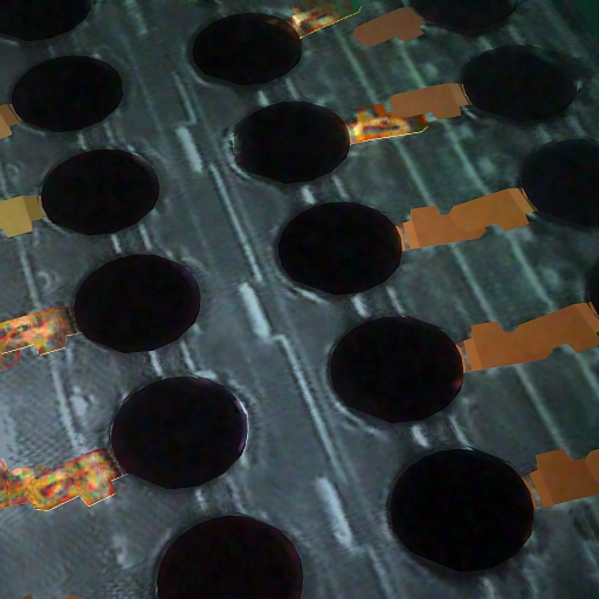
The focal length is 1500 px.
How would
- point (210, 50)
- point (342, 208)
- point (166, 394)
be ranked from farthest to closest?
point (210, 50)
point (342, 208)
point (166, 394)

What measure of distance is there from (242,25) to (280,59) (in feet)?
0.083

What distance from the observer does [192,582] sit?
423 mm

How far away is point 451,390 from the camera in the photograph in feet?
1.513

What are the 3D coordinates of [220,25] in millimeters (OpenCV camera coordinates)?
(-30, -106, 578)

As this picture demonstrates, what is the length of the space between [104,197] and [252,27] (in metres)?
0.101

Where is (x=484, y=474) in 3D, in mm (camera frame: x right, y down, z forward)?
(55, 51, 441)

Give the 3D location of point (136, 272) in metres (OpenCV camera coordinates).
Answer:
(-0.054, -0.009, 0.499)

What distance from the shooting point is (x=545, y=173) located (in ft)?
1.702

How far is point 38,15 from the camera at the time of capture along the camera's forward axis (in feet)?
1.926

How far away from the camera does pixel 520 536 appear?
427 mm

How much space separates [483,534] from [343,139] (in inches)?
6.59

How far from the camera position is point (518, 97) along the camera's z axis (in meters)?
0.544

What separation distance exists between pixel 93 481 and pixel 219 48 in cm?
19.7

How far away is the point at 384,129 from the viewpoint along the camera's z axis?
1.757 ft

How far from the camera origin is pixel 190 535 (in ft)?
1.419

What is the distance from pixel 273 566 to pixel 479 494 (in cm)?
6.4

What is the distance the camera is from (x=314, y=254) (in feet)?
1.640

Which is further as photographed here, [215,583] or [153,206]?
[153,206]

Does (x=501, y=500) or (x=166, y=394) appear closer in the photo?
(x=501, y=500)

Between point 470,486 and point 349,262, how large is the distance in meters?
0.095

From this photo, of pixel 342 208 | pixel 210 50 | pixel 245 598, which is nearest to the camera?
pixel 245 598
